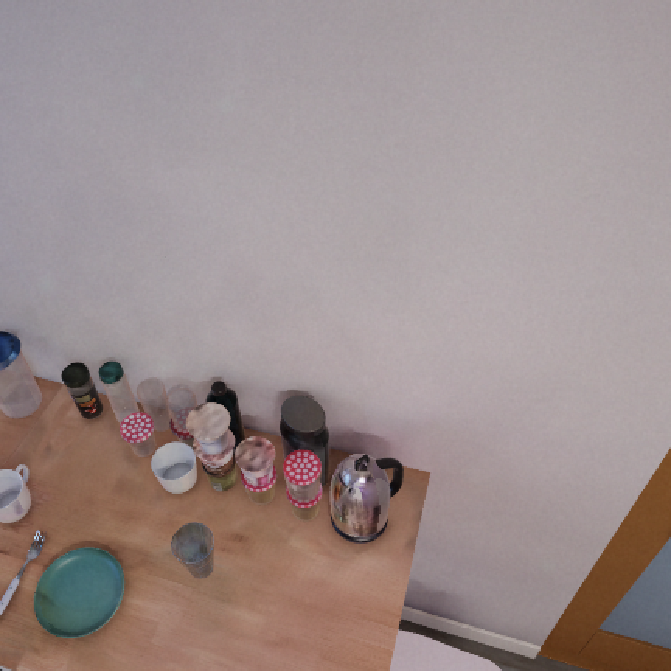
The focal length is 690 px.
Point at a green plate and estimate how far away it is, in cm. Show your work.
Position in the image: (83, 601)
Opposite edges: (34, 592), (123, 592)
Size in the image = 123 - 34 = 89 px
Actual size ≈ 18.7 cm
Depth = focal length · actual size / size in the image = 690 · 18.7 / 89 = 145.0 cm
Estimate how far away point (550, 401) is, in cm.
125.8
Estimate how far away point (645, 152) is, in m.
0.865
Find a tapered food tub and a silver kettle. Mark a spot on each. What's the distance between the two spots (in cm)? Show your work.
Tapered food tub: at (212, 429), depth ≈ 140.2 cm
Silver kettle: at (364, 480), depth ≈ 133.1 cm
Offset across the image ≈ 31.5 cm
Depth offset = 140.2 - 133.1 = 7.1 cm
Total distance = √(offset across the image² + depth offset²) = √(31.5² + 7.1²) = 32.3 cm
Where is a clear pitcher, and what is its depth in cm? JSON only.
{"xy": [19, 385], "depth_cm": 168.0}
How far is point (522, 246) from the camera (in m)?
1.028
